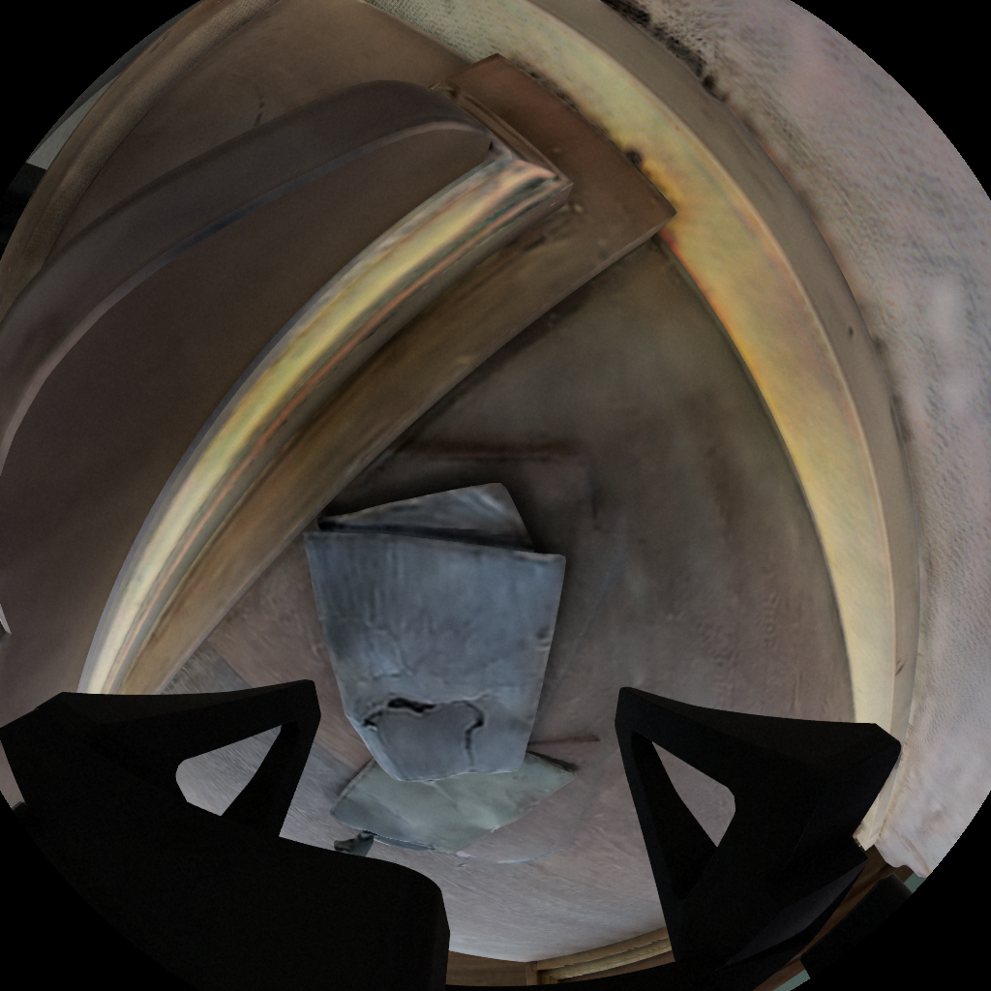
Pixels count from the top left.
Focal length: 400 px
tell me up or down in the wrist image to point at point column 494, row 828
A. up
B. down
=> B
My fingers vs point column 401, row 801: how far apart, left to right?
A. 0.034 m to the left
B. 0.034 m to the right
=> A
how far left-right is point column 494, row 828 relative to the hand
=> 0.008 m to the right
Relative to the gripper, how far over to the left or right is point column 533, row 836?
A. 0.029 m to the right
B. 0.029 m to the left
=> A
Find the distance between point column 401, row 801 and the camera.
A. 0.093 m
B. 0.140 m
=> B
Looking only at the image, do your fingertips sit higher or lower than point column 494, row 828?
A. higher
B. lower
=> A
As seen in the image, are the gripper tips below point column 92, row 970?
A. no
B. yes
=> A
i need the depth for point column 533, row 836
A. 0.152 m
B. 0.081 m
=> A
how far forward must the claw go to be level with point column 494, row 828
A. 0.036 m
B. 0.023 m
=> A
